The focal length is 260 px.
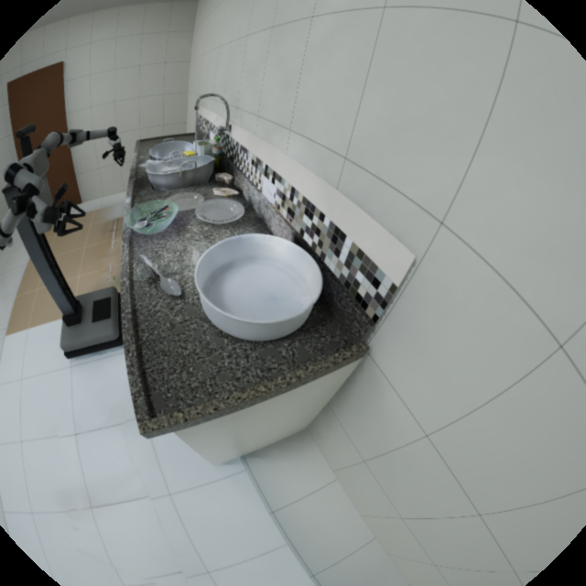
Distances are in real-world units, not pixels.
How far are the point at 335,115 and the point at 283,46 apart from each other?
484mm

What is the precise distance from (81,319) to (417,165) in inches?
78.72

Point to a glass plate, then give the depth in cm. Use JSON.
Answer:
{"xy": [230, 211], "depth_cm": 112.6}

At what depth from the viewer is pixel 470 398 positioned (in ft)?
1.454

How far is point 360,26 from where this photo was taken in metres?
0.387

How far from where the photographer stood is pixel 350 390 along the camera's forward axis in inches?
34.73

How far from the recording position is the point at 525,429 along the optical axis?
314 millimetres

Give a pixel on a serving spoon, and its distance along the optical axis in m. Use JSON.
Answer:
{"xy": [174, 286], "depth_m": 0.771}

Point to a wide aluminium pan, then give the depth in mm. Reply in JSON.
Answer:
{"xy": [245, 303], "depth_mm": 778}

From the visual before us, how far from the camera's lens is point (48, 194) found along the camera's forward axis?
0.816 meters

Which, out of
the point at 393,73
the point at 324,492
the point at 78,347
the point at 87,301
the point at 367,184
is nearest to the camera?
the point at 393,73

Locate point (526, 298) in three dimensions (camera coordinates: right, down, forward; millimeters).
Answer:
(397, 10, 312)

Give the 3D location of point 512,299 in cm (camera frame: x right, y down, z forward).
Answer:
(38.5, 1.2, 33.7)

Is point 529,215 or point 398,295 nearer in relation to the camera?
point 529,215

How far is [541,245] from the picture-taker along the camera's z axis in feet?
0.881

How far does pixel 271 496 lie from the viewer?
1.068 metres

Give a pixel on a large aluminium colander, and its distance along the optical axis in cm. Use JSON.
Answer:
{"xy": [183, 178], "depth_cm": 122.0}

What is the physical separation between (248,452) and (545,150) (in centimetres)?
160.3

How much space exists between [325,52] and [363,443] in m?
1.370

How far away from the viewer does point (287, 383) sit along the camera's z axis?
60.1 cm

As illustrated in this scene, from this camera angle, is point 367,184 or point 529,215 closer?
point 529,215
